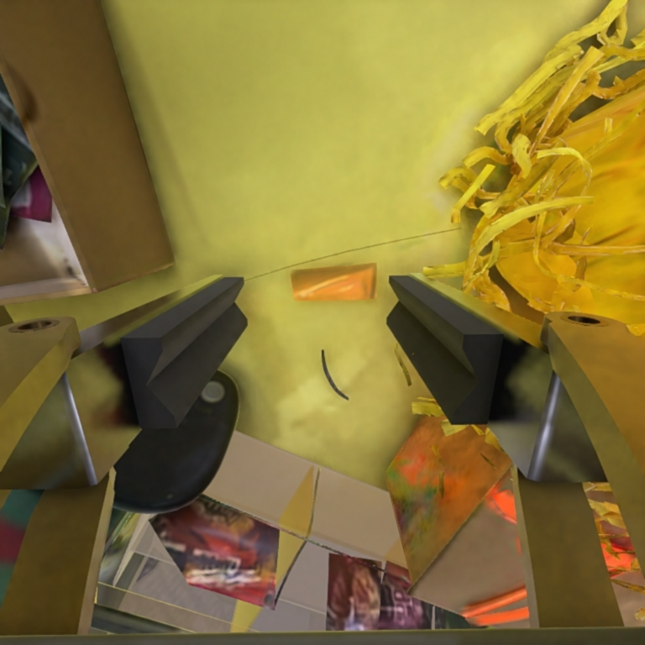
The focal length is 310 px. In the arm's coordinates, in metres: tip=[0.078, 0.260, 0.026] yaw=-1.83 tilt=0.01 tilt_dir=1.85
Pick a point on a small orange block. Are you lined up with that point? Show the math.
Small orange block: pixel (308, 289)
Spot straight below the gripper: (317, 291)
Gap right in the image ≈ -0.003 m
Gap up in the image ≈ 0.001 m
Image right, in the arm's axes = (cos(yaw), sin(yaw)) = (cos(-1.83), sin(-1.83)) = (-0.256, -0.967)
Image up, in the arm's axes = (-sin(yaw), cos(yaw)) = (0.967, -0.256)
Move = gap right · image right + gap up · image up = -0.003 · (-0.256, -0.967) + 0.001 · (0.967, -0.256) = (0.002, 0.003) m
New position = tip + move = (0.078, 0.260) + (0.002, 0.003) = (0.080, 0.263) m
Distance to move = √(0.002² + 0.003²) = 0.004 m
Lined up (within 0.02 m)? 0.004 < 0.02, so yes
